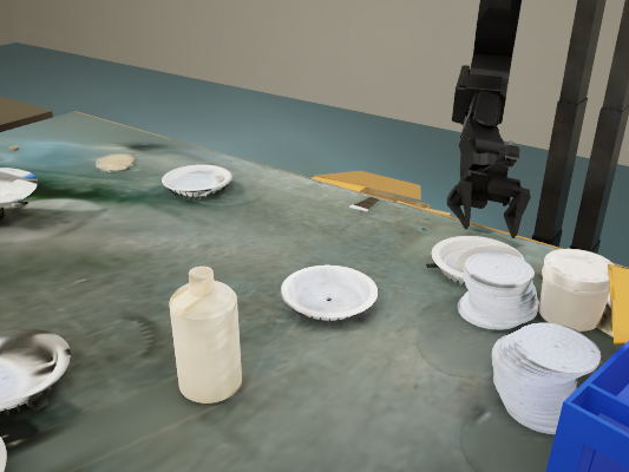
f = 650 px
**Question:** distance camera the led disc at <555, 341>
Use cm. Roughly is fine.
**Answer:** 89 centimeters

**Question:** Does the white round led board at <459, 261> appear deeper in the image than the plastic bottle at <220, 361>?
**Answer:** yes

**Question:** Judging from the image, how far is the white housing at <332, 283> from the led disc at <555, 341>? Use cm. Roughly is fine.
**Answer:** 41 centimeters

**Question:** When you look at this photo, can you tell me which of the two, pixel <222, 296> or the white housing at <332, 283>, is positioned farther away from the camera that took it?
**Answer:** the white housing at <332, 283>

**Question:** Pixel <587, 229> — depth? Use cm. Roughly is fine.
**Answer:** 156 centimeters

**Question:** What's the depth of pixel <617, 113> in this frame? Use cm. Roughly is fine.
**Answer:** 142 centimeters

